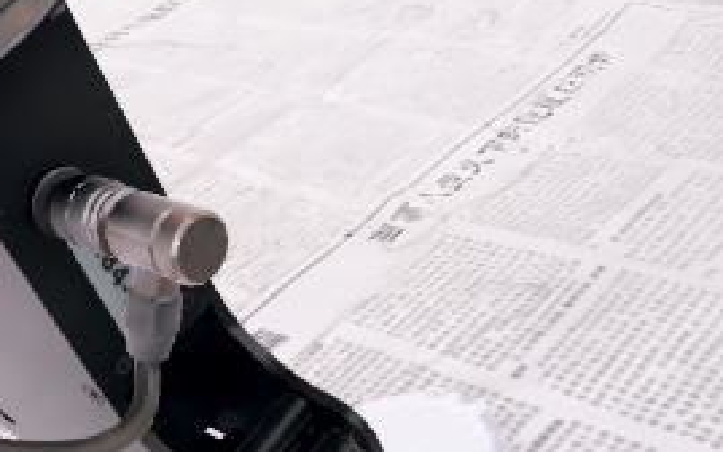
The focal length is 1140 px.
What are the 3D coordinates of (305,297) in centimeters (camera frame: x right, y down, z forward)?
(-1.8, 2.3, 36.6)

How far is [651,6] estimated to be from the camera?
19.69 inches

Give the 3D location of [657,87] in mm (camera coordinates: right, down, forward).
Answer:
(109, -51, 439)

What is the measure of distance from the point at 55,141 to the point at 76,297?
0.022m

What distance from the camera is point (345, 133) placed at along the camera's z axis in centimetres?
45.7

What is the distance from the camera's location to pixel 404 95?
476mm

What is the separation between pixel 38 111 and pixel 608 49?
0.367 m

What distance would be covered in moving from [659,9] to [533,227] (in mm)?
170

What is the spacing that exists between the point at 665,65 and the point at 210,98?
0.632ft

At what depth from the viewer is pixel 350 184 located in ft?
1.388

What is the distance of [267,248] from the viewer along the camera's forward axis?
39.6 cm

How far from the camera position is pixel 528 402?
30.1 cm

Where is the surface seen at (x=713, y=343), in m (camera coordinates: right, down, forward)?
(0.092, 0.031, 0.307)

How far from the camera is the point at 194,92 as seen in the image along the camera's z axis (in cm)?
52.1

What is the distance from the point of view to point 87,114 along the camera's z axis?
150mm

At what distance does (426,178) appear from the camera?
41.7 cm

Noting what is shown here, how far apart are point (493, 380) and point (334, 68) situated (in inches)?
9.13

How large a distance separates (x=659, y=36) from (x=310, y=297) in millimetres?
199
